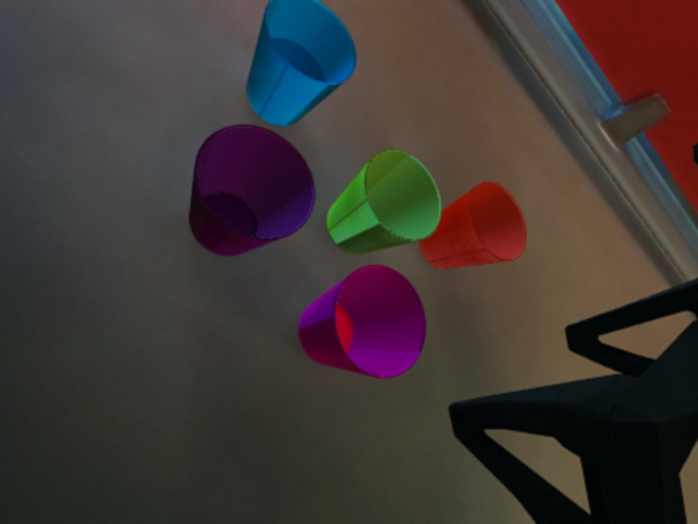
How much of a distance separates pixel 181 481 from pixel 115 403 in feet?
0.212

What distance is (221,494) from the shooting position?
0.870 ft

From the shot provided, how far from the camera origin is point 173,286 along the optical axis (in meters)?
0.281

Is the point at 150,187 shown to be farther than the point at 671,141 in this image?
No

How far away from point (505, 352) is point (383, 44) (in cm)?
38.0

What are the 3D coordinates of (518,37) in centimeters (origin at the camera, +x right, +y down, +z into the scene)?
(24.9, -33.0, 58.2)

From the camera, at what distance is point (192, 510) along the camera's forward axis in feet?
0.835

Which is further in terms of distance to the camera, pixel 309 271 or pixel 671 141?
pixel 671 141

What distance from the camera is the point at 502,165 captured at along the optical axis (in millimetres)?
528

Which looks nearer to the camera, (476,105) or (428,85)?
(428,85)

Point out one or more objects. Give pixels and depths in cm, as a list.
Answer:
- purple plastic cup (245, 173): 29.3 cm
- red plastic cup (490, 210): 39.5 cm
- blue plastic cup (277, 89): 30.4 cm
- magenta plastic cup (383, 328): 31.5 cm
- green plastic cup (403, 216): 35.3 cm

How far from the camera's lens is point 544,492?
5.27 inches

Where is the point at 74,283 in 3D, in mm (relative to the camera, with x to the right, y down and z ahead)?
(-173, 13, 252)

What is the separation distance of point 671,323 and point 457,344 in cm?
51.4

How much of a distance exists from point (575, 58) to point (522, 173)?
0.225 metres

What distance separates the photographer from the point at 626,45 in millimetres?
552

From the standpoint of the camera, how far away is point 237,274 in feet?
1.007

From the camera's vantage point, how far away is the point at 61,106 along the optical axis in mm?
272
